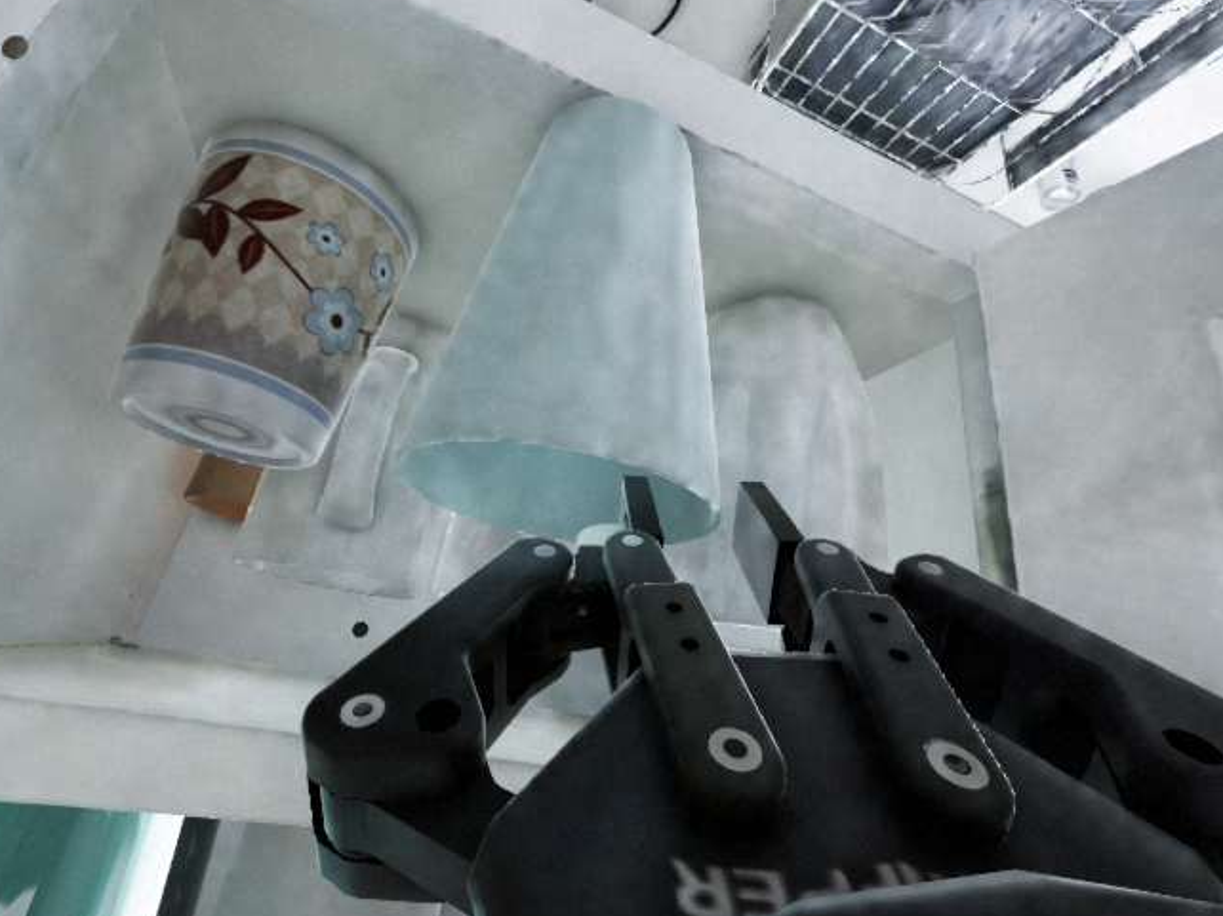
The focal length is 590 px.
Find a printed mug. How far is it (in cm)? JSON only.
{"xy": [244, 259], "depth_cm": 20.2}
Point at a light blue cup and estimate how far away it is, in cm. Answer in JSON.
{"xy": [595, 393], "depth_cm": 12.8}
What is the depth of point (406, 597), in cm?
32.6
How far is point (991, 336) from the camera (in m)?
0.208
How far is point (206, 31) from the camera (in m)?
0.193
